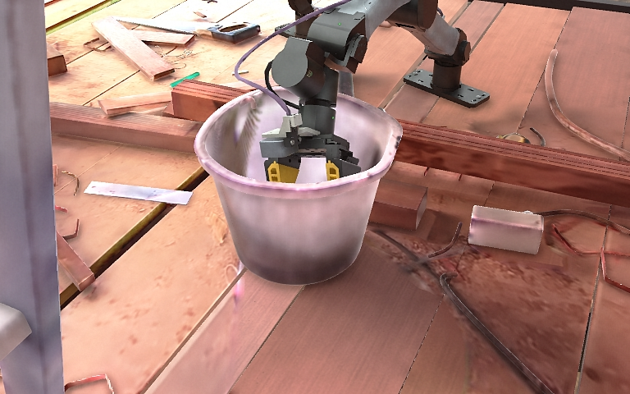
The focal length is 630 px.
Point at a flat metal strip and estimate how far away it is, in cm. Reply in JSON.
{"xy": [178, 197], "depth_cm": 112.2}
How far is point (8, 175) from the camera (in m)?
0.40
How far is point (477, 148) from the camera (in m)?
1.07
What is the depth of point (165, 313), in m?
0.90
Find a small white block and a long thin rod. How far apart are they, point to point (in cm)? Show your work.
Small white block: pixel (522, 233), depth ≈ 96.7 cm
Long thin rod: pixel (443, 281), depth ≈ 92.9 cm
Gap in the image plane ≈ 14.6 cm
Depth gap = 96.7 - 92.9 = 3.8 cm
Total distance = √(gap in the image plane² + depth gap²) = √(14.6² + 3.8²) = 15.1 cm
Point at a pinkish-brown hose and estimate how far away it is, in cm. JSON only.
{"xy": [568, 124], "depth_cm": 129.3}
